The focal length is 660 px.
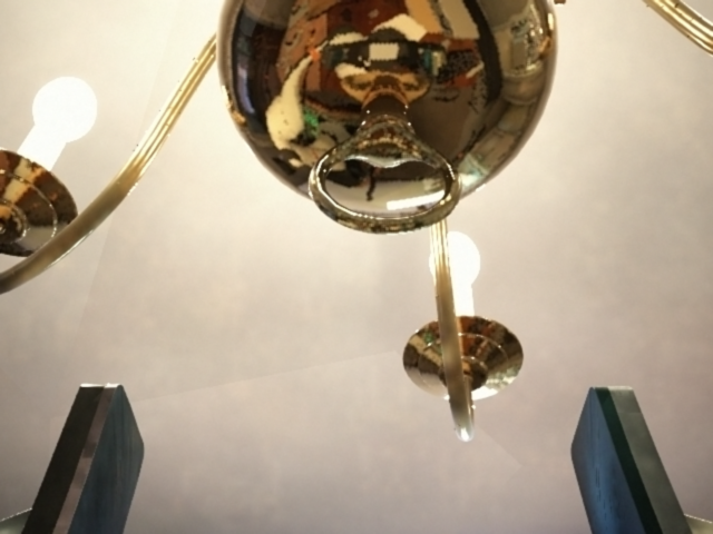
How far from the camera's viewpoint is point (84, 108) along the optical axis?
47.8 cm

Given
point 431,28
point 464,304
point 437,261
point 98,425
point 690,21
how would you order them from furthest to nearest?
point 464,304, point 437,261, point 690,21, point 431,28, point 98,425

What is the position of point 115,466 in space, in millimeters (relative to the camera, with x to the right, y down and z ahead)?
(-42, 35, 116)

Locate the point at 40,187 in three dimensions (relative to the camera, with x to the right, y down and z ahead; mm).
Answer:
(-186, -47, 390)

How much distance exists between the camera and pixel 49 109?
46.4 cm

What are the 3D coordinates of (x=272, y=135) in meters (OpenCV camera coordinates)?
(-0.028, -0.043, 0.217)

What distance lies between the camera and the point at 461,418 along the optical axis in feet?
1.151

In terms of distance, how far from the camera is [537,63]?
206 mm

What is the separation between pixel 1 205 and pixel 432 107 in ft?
0.958

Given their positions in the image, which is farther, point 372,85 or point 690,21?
point 690,21

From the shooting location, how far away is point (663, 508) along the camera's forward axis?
0.101 meters

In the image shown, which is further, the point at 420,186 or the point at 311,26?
the point at 420,186

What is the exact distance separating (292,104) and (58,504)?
0.139 m

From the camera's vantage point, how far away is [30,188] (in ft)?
1.268

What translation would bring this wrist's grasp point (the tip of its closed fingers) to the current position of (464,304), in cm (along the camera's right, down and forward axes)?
(8.1, 0.9, 36.4)

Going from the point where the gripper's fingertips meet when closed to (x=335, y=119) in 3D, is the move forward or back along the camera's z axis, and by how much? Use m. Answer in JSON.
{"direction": "forward", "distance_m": 0.070}

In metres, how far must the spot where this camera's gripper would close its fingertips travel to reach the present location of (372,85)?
0.097

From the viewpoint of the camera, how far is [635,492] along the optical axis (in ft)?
0.339

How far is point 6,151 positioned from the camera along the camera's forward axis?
0.377 m

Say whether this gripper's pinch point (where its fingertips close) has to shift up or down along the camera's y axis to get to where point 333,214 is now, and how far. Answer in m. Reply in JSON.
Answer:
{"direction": "up", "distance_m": 0.033}

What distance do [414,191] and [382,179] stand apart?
13 millimetres

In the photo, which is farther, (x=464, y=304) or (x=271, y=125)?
(x=464, y=304)

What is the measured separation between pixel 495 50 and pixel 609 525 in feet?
0.448

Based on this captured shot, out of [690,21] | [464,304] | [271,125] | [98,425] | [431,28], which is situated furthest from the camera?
[464,304]

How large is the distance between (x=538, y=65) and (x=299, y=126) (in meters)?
0.077

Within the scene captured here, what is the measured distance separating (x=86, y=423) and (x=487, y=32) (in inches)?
5.91

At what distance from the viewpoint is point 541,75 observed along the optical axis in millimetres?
210
